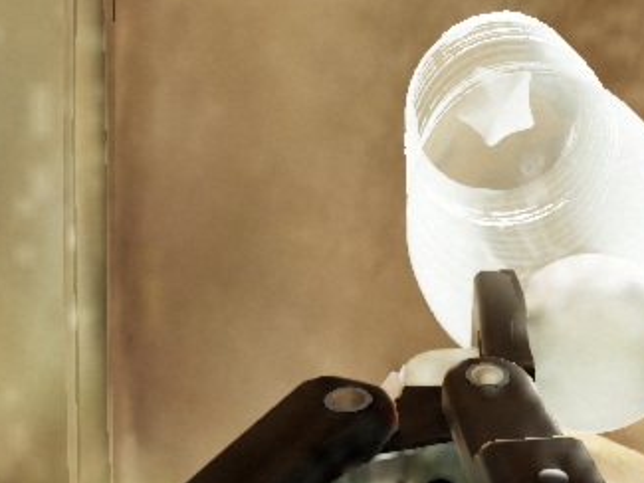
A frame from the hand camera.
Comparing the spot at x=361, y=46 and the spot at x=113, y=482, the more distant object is the spot at x=113, y=482.
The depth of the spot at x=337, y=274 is 363 mm.
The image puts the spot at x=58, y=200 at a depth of 380 mm.
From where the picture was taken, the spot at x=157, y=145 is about 356 mm away.
